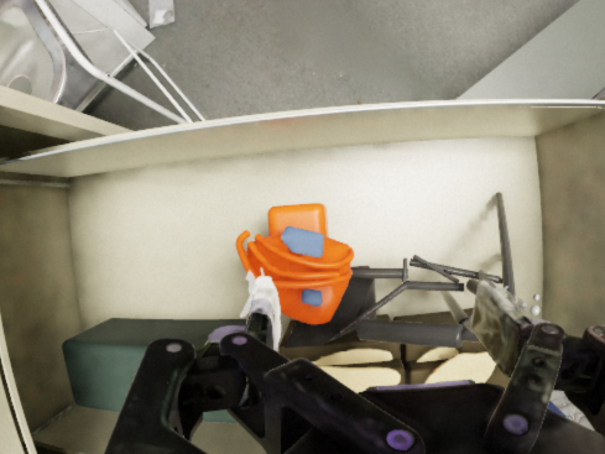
The vector from the small black tripod at pixel [389, 334] to the spot at pixel [170, 172] has a length of 347 millimetres.
The small black tripod at pixel [389, 334] sits 274 millimetres from the camera.
The estimated depth of the spot at pixel [286, 115] from the camera is 234 millimetres.
Measured in 3D, the distance from the spot at pixel [348, 194] to the spot at pixel [103, 257] is 341 millimetres.
The distance from the camera to the spot at pixel [604, 78] is 656 millimetres.
